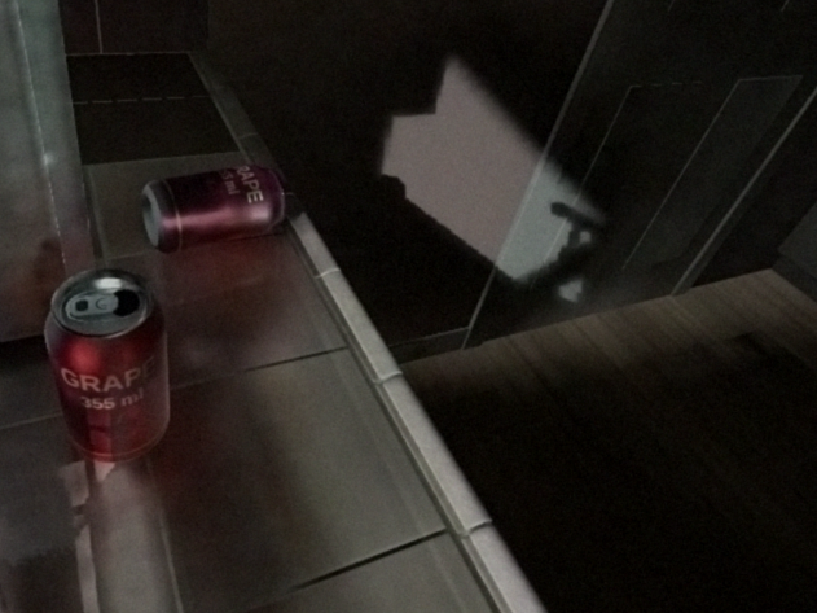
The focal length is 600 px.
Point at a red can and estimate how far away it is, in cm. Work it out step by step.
Position in the image: (132, 416)
Edges: (54, 378), (166, 351)
Size in the image = sqrt((166 - 54)^2 + (378 - 351)^2) = 115 px
Real size ≈ 6.3 cm
Depth = focal length * real size / size in the image = 600 * 6.3 / 115 = 32.9 cm
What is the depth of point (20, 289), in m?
0.40
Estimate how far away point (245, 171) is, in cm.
55.4
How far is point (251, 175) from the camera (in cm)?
55.1
